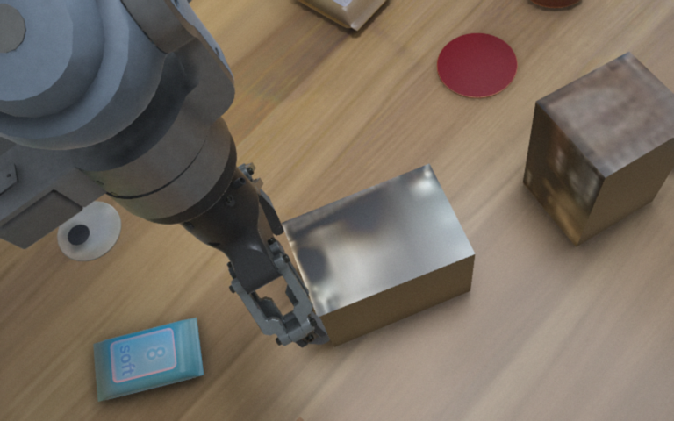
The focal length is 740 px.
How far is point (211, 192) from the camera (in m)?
0.399
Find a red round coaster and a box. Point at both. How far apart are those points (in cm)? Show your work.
Red round coaster: at (480, 57), depth ~ 81.9 cm
Box: at (360, 259), depth ~ 63.3 cm
Offset in the image plane ~ 25.2 cm
Depth offset = 81.9 - 63.3 = 18.6 cm
Total distance = sqrt(offset in the image plane**2 + depth offset**2) = sqrt(25.2**2 + 18.6**2) = 31.3 cm
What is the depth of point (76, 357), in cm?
72.4
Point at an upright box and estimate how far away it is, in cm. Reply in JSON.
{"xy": [582, 171], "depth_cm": 61.5}
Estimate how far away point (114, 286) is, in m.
0.753
